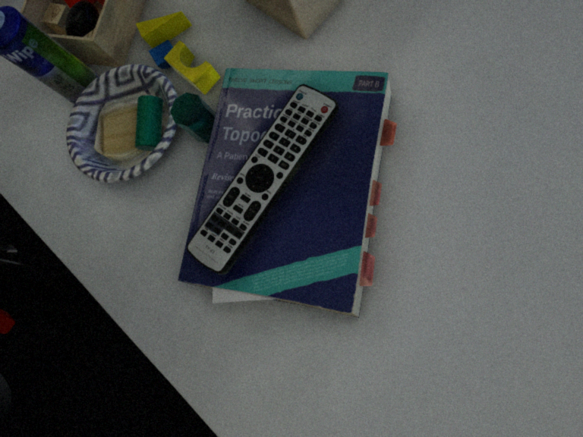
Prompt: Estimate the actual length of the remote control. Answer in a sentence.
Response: In real life, the remote control is about 20.6 cm long.

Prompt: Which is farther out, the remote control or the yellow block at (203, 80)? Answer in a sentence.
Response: Between the yellow block at (203, 80) and the remote control, the one that lies farther from the camera is the yellow block.

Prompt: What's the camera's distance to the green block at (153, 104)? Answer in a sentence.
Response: Along the camera's viewing axis, the green block at (153, 104) is 56.9 cm out.

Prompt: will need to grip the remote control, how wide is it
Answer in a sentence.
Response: The remote control measures 5.1 cm across.

